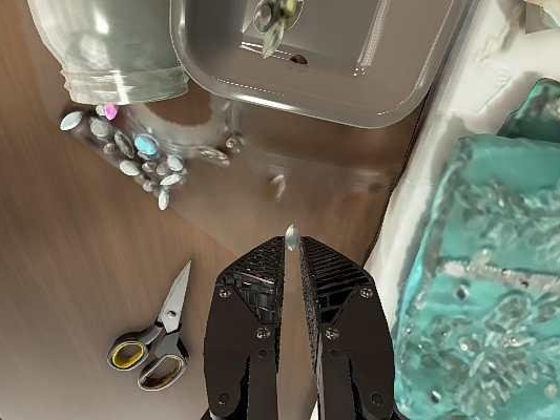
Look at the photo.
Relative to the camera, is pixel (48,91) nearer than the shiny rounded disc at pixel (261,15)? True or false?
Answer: false
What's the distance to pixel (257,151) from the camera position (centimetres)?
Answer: 21.9 cm
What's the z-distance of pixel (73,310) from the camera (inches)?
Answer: 11.7 in
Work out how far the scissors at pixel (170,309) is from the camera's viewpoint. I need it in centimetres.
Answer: 28.6 cm
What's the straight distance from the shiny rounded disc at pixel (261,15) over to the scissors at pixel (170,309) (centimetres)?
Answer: 24.5 cm
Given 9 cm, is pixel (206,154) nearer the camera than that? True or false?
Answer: false
